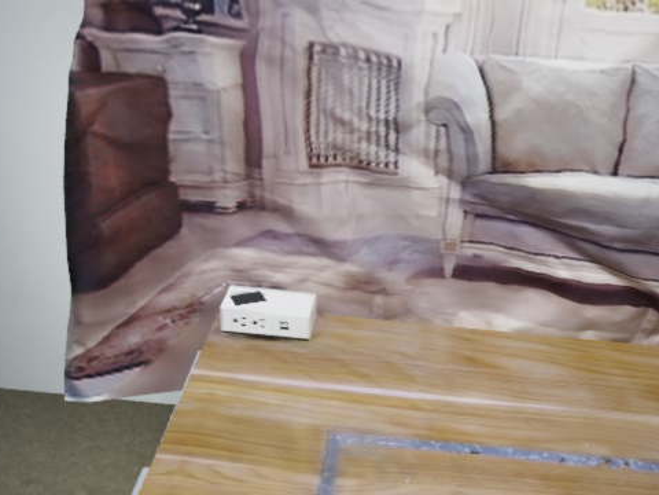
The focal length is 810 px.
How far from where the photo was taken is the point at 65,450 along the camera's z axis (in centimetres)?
222.6

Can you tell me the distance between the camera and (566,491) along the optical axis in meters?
0.992

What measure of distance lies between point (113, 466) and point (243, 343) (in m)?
1.136

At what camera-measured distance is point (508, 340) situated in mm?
1263

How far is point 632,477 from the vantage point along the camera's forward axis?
3.331 feet

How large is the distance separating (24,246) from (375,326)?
50.02 inches

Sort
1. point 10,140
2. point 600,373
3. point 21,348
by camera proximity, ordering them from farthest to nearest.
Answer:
1. point 21,348
2. point 10,140
3. point 600,373

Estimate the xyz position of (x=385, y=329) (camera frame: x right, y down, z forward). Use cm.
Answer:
(8.8, 12.9, 127.7)

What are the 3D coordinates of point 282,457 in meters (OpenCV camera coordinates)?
(-0.060, 0.266, 1.027)

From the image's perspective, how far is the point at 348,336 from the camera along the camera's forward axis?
1.258 meters

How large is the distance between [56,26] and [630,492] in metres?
1.558

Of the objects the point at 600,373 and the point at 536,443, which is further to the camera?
the point at 600,373

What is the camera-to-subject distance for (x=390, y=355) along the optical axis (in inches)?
47.98

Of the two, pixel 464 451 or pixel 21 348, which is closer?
pixel 464 451

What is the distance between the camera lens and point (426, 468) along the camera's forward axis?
40.10 inches

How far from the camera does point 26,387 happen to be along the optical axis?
242.8cm

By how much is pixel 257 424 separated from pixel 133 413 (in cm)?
139.1
